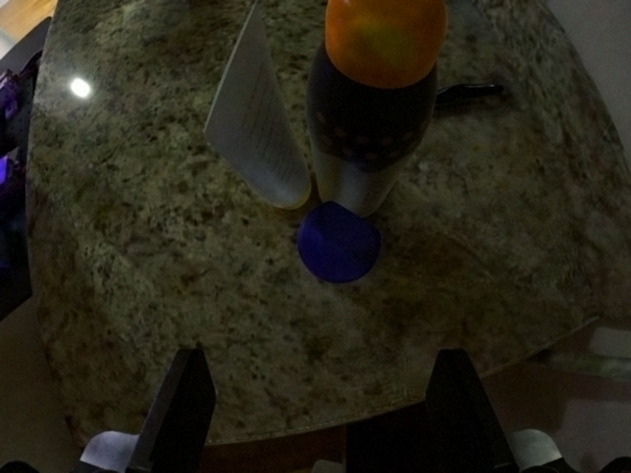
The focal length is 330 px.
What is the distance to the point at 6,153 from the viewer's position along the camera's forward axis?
386 mm

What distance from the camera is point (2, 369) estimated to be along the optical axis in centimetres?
77.3

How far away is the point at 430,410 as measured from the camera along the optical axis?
0.251 ft

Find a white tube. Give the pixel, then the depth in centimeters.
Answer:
[245, 85], 10.8 centimeters

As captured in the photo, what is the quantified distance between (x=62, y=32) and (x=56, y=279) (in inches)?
13.56

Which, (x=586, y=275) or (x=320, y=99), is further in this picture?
(x=586, y=275)

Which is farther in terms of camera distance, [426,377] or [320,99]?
[426,377]

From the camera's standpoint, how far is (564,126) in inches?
8.75

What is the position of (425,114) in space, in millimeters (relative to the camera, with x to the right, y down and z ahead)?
(37, -41, 101)

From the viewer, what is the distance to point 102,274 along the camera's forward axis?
0.822 ft

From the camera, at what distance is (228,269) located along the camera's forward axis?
0.248 m

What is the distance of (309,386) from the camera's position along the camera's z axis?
0.774 ft

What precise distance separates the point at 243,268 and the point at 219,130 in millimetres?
162

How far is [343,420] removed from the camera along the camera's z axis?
9.12 inches

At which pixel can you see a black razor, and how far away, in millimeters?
(456,91), 250 millimeters

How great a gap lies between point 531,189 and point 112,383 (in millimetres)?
423

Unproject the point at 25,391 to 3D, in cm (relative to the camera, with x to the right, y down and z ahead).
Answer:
(-119.3, 63.6, 85.0)

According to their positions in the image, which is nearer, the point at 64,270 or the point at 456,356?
the point at 456,356

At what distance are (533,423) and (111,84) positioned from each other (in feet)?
2.424
